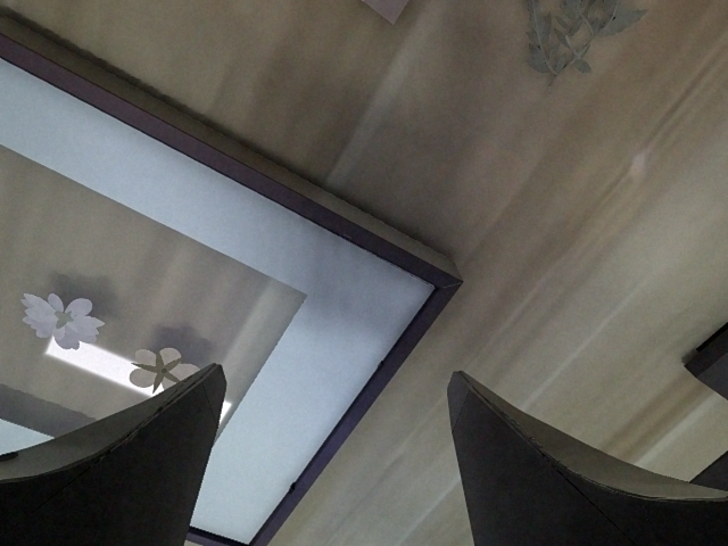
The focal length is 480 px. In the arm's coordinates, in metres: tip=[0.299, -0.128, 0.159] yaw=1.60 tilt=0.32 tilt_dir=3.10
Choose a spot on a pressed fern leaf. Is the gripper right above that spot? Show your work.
Pressed fern leaf: at (534, 10)
Spot straight below the gripper: (340, 254)
Error right in the picture ~ 0.075 m
Error up in the picture ~ 0.101 m
Picture right, in the arm's axes = (cos(yaw), sin(yaw)) = (cos(1.60), sin(1.60)) = (-0.029, 1.000)
Picture up, in the arm's axes = (-sin(yaw), cos(yaw)) = (-1.000, -0.029)
Move = error right * picture right + error up * picture up = 0.075 * (-0.029, 1.000) + 0.101 * (-1.000, -0.029) = (-0.103, 0.072) m
Goal = tip + move = (0.299, -0.128) + (-0.103, 0.072) = (0.196, -0.056) m
Distance to move = sqrt((-0.103)**2 + 0.072**2) = 0.126 m
Lined up (within 0.02 m)? 0.126 >= 0.02, so no
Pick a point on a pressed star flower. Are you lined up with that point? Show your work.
Pressed star flower: at (156, 374)
Spot straight below the gripper: (340, 254)
Error right in the picture ~ -0.091 m
Error up in the picture ~ -0.069 m
Picture right, in the arm's axes = (cos(yaw), sin(yaw)) = (cos(1.60), sin(1.60)) = (-0.029, 1.000)
Picture up, in the arm's axes = (-sin(yaw), cos(yaw)) = (-1.000, -0.029)
Move = error right * picture right + error up * picture up = -0.091 * (-0.029, 1.000) + (-0.069) * (-1.000, -0.029) = (0.072, -0.089) m
Goal = tip + move = (0.299, -0.128) + (0.072, -0.089) = (0.371, -0.217) m
Distance to move = sqrt(0.072**2 + (-0.089)**2) = 0.114 m
Lined up (within 0.02 m)? 0.114 >= 0.02, so no
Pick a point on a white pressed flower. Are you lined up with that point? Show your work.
White pressed flower: at (73, 323)
Spot straight below the gripper: (340, 254)
Error right in the picture ~ -0.125 m
Error up in the picture ~ -0.039 m
Picture right, in the arm's axes = (cos(yaw), sin(yaw)) = (cos(1.60), sin(1.60)) = (-0.029, 1.000)
Picture up, in the arm's axes = (-sin(yaw), cos(yaw)) = (-1.000, -0.029)
Move = error right * picture right + error up * picture up = -0.125 * (-0.029, 1.000) + (-0.039) * (-1.000, -0.029) = (0.043, -0.124) m
Goal = tip + move = (0.299, -0.128) + (0.043, -0.124) = (0.342, -0.252) m
Distance to move = sqrt(0.043**2 + (-0.124)**2) = 0.131 m
Lined up (within 0.02 m)? 0.131 >= 0.02, so no
